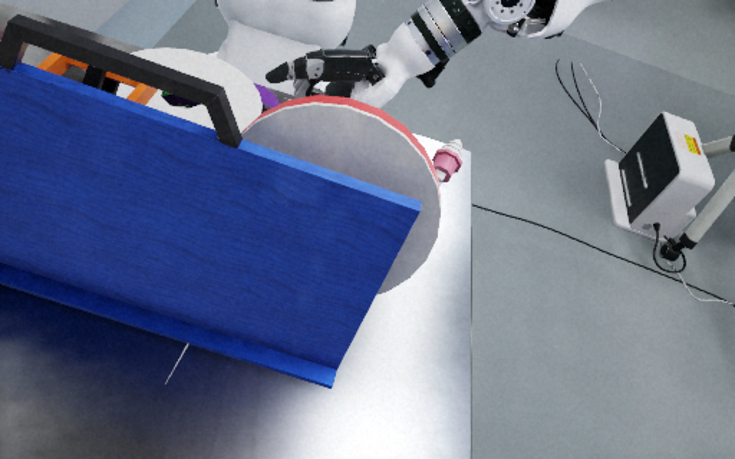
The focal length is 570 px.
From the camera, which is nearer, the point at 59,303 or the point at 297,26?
the point at 59,303

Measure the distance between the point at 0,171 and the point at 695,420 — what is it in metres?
1.642

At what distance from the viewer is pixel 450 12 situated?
53.6 centimetres

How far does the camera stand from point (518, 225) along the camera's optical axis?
1.768 metres

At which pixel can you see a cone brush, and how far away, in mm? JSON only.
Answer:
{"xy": [452, 151], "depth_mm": 612}

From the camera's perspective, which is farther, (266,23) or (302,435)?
(266,23)

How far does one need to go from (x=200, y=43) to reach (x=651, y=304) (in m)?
1.664

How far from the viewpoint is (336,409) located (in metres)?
0.423

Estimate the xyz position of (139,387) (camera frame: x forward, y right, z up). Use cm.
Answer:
(39.3, -15.7, -11.0)

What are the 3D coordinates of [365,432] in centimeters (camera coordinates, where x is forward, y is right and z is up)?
(41.8, -0.2, -14.9)

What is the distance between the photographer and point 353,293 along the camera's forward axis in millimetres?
364

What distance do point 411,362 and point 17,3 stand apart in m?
1.428

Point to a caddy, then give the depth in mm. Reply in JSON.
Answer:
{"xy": [118, 220], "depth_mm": 355}

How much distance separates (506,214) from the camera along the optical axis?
177.6 centimetres

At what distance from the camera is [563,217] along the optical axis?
6.094 ft

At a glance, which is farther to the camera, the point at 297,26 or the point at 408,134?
the point at 297,26

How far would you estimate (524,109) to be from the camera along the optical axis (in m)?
2.222

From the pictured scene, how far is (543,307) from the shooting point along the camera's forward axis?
62.00 inches

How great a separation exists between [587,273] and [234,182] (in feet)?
5.233
